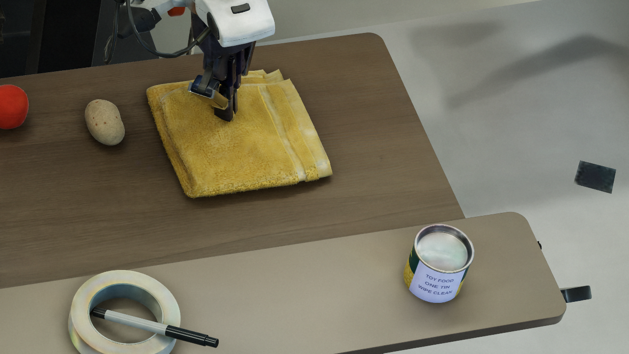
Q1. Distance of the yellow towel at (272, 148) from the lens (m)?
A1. about 2.84 metres

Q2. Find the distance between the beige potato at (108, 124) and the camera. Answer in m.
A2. about 2.81 metres

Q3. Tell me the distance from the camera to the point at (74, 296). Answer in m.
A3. about 2.49 metres

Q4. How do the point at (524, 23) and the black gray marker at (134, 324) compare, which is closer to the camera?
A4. the black gray marker at (134, 324)

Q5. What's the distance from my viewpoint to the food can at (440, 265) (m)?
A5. about 2.58 metres

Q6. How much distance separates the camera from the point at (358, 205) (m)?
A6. about 2.85 metres

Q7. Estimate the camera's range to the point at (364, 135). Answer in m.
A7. about 2.92 metres

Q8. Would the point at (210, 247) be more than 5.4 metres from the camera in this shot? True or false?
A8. false

